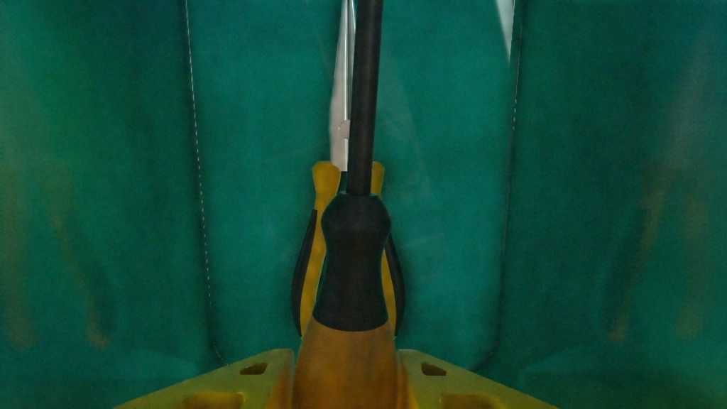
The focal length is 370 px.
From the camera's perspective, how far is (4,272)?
0.078m

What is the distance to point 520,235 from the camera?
164 millimetres

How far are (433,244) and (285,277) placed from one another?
7.4 centimetres

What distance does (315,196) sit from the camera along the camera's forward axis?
17.3 cm

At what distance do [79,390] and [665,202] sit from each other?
0.157 m

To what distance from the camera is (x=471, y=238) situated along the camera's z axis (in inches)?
7.03

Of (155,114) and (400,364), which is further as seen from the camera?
(155,114)

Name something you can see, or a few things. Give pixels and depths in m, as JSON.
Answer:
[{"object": "screwdriver", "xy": [353, 230], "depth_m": 0.070}]

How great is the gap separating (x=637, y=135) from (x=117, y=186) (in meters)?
0.150

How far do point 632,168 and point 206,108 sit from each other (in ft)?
0.524

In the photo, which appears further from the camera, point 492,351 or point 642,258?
point 492,351

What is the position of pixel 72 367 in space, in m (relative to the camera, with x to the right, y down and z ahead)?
(-0.076, 0.043, 0.096)

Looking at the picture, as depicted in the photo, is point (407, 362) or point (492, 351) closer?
point (407, 362)

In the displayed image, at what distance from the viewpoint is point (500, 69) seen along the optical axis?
164 mm

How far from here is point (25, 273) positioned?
0.083 meters

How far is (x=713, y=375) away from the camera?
3.02 inches

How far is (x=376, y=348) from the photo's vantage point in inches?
2.89

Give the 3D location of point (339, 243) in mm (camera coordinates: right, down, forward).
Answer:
(-5, 8, 72)
